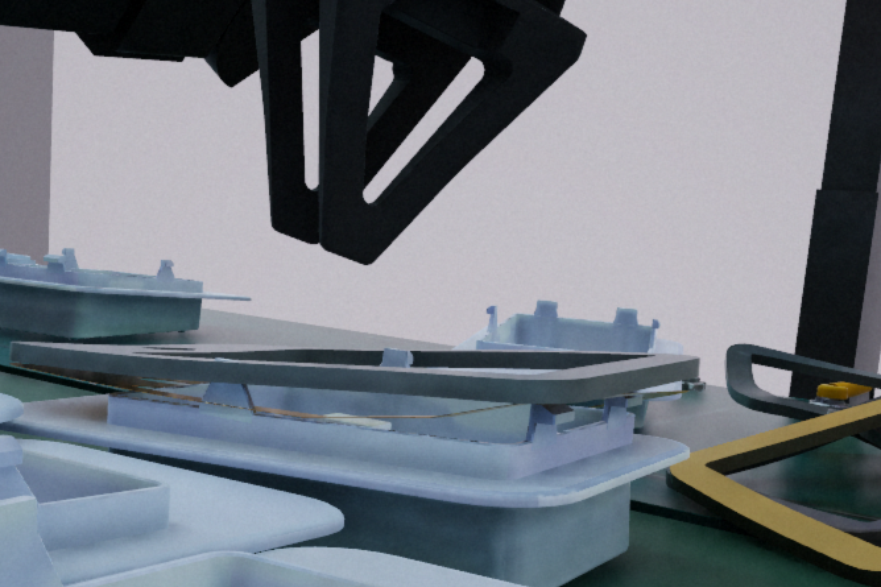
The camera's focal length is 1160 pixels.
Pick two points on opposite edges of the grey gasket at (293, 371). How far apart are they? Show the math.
Physical span ~ 15.9 cm
Endpoints: (58, 367), (688, 379)
Span in the image = sqrt((688 - 58)**2 + (379 - 367)**2) = 630 px
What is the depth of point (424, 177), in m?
0.295
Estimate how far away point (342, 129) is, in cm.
28.3
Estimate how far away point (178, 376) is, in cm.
27.8
